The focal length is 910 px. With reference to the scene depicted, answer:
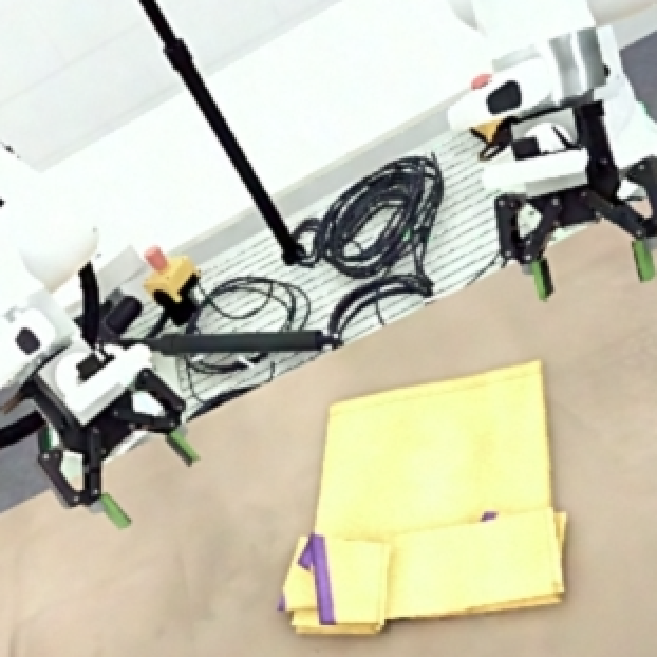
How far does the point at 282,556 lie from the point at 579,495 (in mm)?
313

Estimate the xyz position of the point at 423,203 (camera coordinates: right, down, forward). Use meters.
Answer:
(0.155, -0.202, 1.518)

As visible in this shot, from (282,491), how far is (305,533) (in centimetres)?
7.3

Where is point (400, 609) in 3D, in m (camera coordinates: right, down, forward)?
(0.067, 0.261, 0.827)

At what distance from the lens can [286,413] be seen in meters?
1.101

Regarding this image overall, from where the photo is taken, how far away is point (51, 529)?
3.704 feet

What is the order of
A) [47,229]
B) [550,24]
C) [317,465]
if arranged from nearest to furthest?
[550,24] → [47,229] → [317,465]

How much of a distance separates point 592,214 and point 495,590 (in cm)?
34.1

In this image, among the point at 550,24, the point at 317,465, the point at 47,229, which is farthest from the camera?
the point at 317,465

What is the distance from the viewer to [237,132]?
186.3cm

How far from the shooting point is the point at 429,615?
0.820 meters

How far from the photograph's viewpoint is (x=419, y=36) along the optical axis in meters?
1.813

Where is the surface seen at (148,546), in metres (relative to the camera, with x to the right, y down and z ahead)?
(-0.210, 0.254, 1.037)

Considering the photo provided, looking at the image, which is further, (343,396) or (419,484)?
(343,396)

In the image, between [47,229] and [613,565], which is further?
[47,229]

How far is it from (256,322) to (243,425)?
1.275 feet

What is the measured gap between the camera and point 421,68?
5.653 ft

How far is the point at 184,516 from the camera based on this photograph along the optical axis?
1.047 m

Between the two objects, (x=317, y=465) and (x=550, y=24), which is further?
(x=317, y=465)

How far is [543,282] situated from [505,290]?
0.246 m

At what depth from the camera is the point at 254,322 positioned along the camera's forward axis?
1485 millimetres

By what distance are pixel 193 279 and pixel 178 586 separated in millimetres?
651

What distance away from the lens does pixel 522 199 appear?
84.4 centimetres
